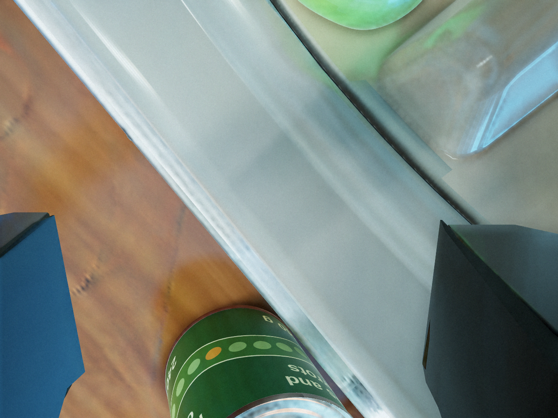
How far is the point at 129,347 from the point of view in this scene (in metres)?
0.24

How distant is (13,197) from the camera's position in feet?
0.70

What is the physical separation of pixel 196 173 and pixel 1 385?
3.69 inches

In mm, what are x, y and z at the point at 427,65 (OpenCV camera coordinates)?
(31, -30, 113)

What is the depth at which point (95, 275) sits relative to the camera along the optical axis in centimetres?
22.9

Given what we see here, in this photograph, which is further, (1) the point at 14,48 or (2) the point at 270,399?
(1) the point at 14,48

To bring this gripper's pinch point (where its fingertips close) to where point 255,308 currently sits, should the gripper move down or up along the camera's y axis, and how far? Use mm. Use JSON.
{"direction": "down", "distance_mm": 35}

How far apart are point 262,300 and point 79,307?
8.2 centimetres

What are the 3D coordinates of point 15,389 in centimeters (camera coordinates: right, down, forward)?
(-2.8, 1.9, 5.6)

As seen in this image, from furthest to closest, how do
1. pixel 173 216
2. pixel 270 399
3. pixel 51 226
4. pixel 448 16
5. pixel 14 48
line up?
1. pixel 173 216
2. pixel 14 48
3. pixel 270 399
4. pixel 448 16
5. pixel 51 226

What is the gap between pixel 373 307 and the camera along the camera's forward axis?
0.13 meters

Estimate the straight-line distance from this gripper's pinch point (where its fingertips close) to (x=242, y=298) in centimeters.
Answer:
18.0

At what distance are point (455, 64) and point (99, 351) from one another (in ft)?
0.64

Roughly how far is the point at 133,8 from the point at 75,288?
13.6 centimetres

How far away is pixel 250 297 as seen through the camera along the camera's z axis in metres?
0.25

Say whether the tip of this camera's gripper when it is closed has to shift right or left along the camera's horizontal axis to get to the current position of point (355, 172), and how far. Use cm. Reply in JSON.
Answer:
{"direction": "right", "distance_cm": 2.2}

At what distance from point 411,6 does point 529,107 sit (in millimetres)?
37

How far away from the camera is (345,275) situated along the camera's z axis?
0.13 m

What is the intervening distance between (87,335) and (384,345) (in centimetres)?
15.4

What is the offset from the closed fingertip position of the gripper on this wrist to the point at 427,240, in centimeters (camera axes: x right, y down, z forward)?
(3.7, -0.5, 4.5)

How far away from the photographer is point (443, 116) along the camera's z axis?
117 millimetres

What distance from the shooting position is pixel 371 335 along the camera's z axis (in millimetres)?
128

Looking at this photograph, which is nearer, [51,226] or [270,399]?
[51,226]

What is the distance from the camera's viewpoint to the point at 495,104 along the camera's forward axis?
0.11 metres

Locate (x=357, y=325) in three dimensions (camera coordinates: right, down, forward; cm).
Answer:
(1.9, 2.9, 13.0)

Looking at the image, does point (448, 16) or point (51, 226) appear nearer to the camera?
point (51, 226)

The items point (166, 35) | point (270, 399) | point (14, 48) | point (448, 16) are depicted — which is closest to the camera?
point (448, 16)
